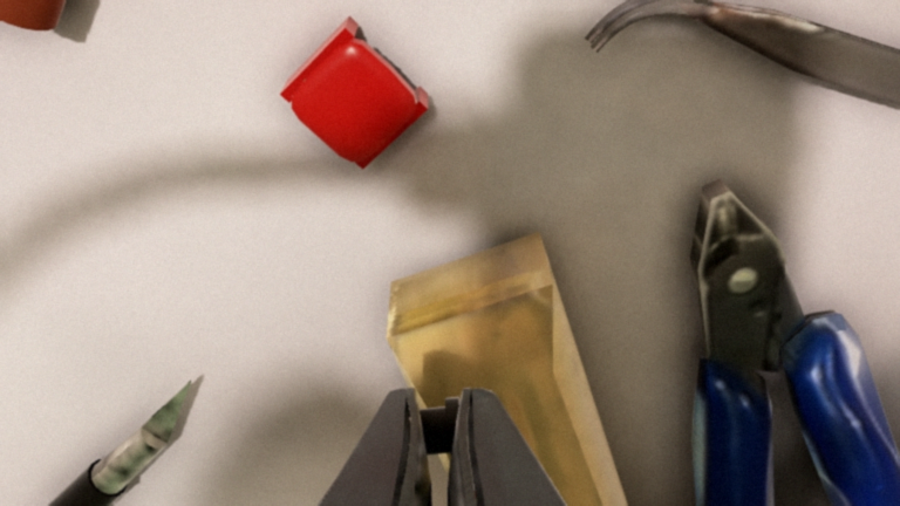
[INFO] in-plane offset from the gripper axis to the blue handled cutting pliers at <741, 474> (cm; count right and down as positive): (6.0, 4.4)
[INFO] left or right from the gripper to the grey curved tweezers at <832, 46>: right
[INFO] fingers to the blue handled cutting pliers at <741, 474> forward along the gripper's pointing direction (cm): 3.2
